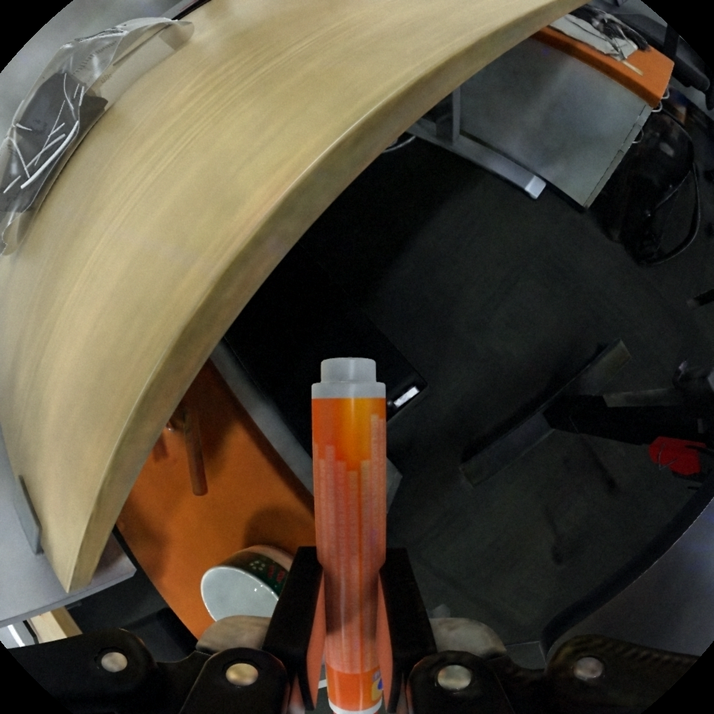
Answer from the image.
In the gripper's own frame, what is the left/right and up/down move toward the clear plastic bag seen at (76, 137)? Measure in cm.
31.1 centimeters left / 30.7 centimeters up
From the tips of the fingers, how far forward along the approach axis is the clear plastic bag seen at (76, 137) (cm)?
10.2 centimeters
